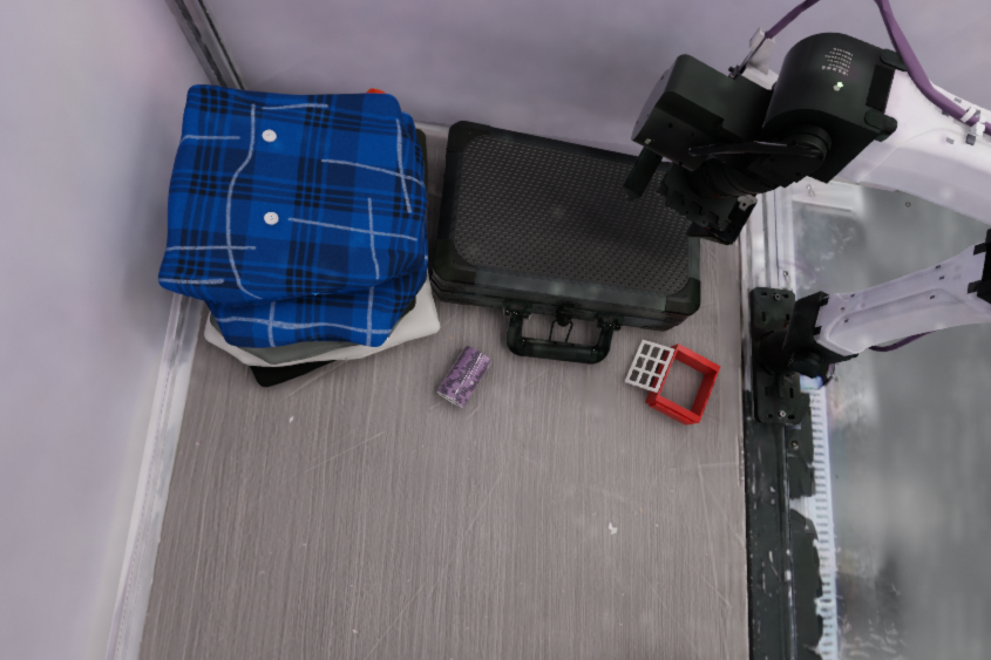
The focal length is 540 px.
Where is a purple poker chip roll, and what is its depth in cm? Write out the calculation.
Location: (467, 379)
Endpoints: (449, 400), (479, 351)
Apparent size = √((479 - 449)² + (400 - 351)²) = 57 px
Physical size ≈ 7.0 cm
Distance = focal length · physical size / apparent size = 540 · 7.0 / 57 = 66.3 cm
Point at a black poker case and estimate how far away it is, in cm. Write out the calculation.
Location: (520, 258)
Endpoints: (437, 231), (699, 263)
Apparent size = √((699 - 437)² + (263 - 231)²) = 264 px
Physical size ≈ 33.0 cm
Distance = focal length · physical size / apparent size = 540 · 33.0 / 264 = 67.5 cm
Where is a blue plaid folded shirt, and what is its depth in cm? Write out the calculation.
Location: (355, 176)
Endpoints: (290, 297), (300, 95)
Apparent size = √((300 - 290)² + (297 - 95)²) = 202 px
Physical size ≈ 21.0 cm
Distance = focal length · physical size / apparent size = 540 · 21.0 / 202 = 56.1 cm
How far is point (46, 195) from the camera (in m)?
0.429
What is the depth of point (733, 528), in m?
0.740
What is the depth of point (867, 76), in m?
0.353
